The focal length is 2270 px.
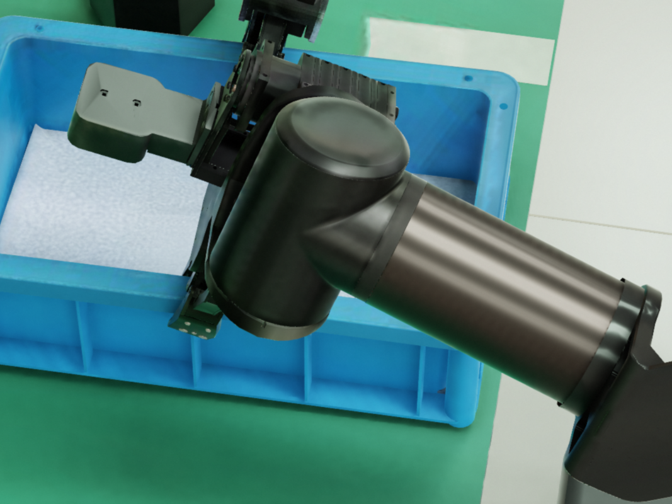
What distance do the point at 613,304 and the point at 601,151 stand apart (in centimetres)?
163.9

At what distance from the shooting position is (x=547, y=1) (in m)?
1.80

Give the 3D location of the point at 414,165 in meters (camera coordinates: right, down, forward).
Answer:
(0.057, -0.063, 1.652)

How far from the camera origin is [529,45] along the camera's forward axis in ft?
5.79

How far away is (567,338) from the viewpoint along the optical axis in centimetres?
121.6

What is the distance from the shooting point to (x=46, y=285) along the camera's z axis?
1.47 metres

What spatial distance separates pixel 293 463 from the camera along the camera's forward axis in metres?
1.51

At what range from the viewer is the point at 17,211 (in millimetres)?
1628

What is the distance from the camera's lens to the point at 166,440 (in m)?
1.52

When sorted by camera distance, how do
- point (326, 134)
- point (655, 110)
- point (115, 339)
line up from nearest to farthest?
point (326, 134)
point (115, 339)
point (655, 110)

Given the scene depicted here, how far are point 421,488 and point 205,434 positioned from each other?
15.1 cm

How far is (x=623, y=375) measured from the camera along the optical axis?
46.58 inches

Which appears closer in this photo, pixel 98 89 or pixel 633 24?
pixel 98 89

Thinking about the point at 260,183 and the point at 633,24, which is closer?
the point at 260,183

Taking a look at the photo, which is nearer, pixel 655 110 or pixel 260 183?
pixel 260 183

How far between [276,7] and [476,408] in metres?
0.30

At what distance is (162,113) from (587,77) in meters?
1.65

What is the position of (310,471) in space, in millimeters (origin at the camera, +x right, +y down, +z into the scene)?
(-17, 146, 1508)

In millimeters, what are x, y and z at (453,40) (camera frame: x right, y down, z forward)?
(91, -165, 1768)

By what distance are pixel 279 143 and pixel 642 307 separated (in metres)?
0.21

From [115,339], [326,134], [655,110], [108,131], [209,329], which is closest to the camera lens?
[326,134]

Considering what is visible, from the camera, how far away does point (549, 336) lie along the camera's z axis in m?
1.22

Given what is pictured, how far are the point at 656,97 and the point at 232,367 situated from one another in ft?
4.82
